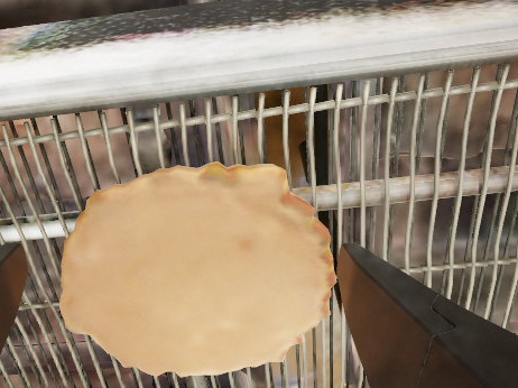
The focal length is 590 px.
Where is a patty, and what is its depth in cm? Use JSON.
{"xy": [153, 251], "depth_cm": 18.5}
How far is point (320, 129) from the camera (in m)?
1.024
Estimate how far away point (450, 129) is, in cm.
52.2
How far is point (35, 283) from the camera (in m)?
0.547
